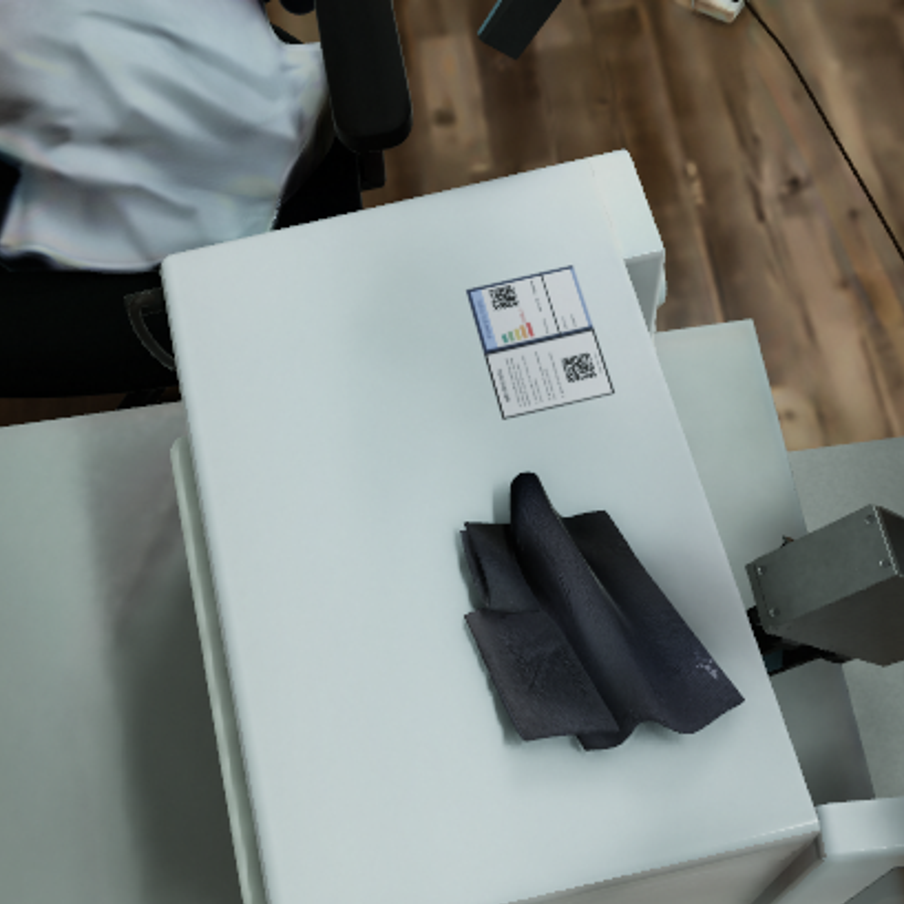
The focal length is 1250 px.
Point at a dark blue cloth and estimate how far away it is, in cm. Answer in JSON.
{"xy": [560, 661], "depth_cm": 63.5}
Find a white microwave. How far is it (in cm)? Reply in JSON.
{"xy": [524, 314], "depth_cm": 73.3}
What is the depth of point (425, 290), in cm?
74.5
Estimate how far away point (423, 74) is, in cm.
213.2
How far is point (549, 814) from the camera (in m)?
0.623
